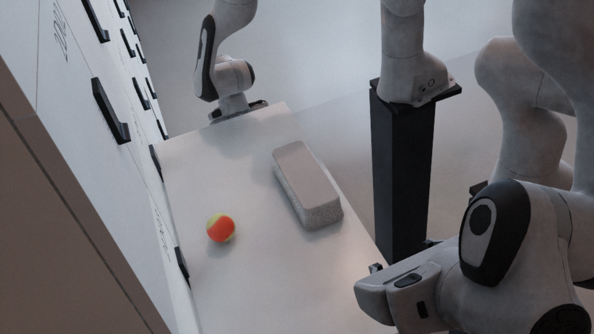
Prompt: What gripper opening do I need for the tennis ball @ (221,228), in cm?
Response: About 6.5 cm, judging by the image.

